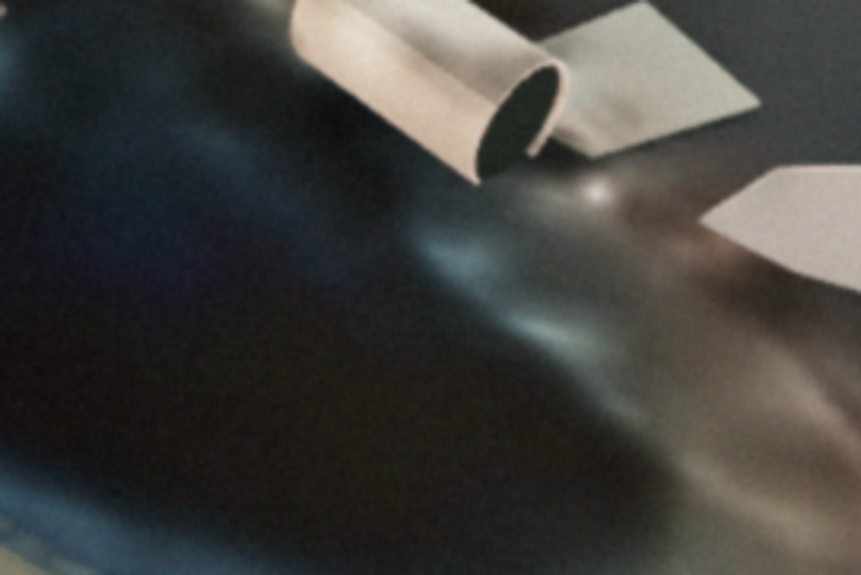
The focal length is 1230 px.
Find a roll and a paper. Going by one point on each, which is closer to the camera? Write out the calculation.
Roll: at (370, 46), depth ≈ 21.0 cm
Paper: at (633, 84), depth ≈ 24.5 cm
Compare the depths: 21.0 < 24.5
Answer: roll
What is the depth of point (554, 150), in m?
0.228
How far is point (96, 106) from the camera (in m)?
0.213
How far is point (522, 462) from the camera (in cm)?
17.8
